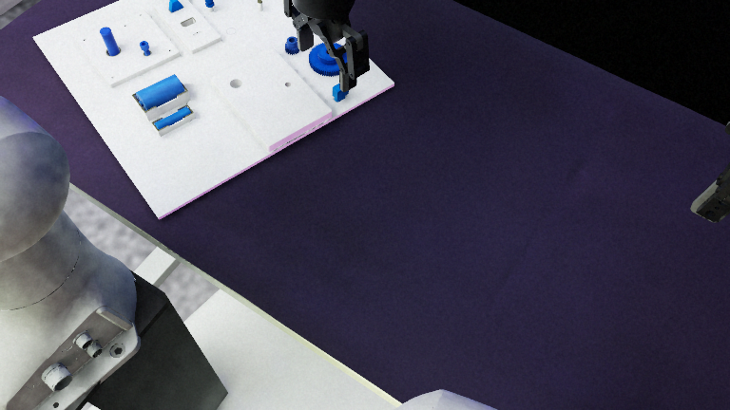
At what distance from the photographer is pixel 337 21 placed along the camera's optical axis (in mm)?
689

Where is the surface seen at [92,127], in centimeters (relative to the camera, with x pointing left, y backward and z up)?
(37.3, -81.9, 10.6)

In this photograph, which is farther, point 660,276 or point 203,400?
point 203,400

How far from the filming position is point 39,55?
88.0cm

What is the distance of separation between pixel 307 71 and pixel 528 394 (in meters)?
0.532

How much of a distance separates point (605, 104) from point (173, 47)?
642mm

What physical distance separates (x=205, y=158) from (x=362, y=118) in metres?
0.224

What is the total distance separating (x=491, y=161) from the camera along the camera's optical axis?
822mm

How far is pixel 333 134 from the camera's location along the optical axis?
833 millimetres

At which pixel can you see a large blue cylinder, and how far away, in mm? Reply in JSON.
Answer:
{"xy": [154, 95], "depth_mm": 806}

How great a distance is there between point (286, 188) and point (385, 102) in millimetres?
202

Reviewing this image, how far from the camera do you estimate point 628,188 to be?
2.660 feet

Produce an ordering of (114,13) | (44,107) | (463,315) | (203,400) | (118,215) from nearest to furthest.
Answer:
(463,315) → (118,215) → (44,107) → (114,13) → (203,400)

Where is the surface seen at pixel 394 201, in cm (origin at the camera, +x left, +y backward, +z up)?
(-3.9, -78.2, 0.4)

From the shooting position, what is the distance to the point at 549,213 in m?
0.785

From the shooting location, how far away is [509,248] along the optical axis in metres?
0.756

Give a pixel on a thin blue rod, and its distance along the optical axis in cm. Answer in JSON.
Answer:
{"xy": [178, 117], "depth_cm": 81.0}

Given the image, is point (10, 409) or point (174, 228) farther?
point (174, 228)

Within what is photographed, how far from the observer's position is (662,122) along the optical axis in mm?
872
